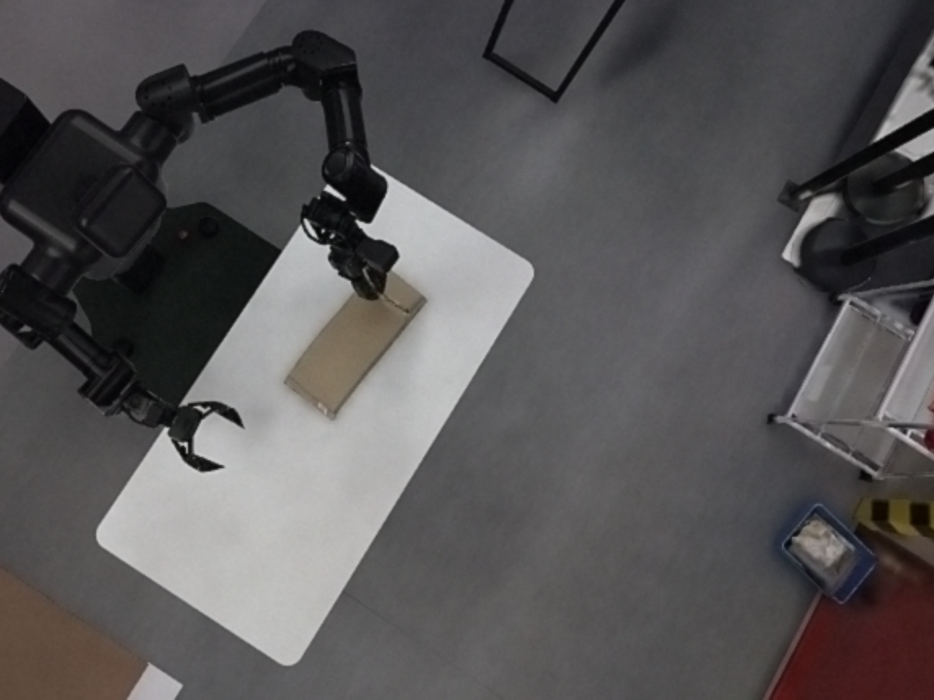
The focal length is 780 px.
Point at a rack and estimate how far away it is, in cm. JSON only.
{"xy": [902, 387], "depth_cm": 241.7}
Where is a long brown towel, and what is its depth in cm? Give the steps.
Position in the image: (376, 320)
Opposite edges: (307, 400), (401, 279)
Apparent size = sqrt((401 - 307)**2 + (400 - 279)**2) = 153 px
Actual size ~ 39.2 cm
Depth = focal length * actual size / apparent size = 780 * 39.2 / 153 = 199.8 cm
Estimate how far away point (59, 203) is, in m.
1.424
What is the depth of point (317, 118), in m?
2.930
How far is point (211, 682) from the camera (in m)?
2.629
